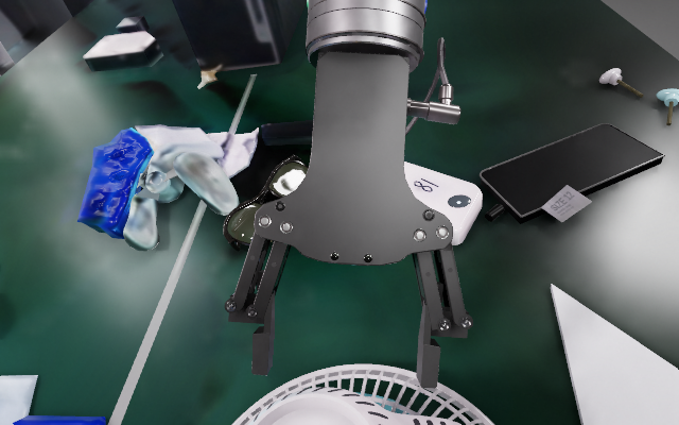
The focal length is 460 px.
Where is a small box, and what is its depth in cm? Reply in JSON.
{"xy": [125, 52], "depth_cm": 86.3}
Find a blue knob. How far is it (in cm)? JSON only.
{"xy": [668, 98], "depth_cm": 50.4}
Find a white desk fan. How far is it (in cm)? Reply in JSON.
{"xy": [338, 409], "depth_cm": 19.0}
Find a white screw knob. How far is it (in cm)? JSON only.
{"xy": [615, 73], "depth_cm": 55.1}
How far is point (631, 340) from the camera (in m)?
0.33
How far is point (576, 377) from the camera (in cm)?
31.6
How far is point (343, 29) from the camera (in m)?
0.20
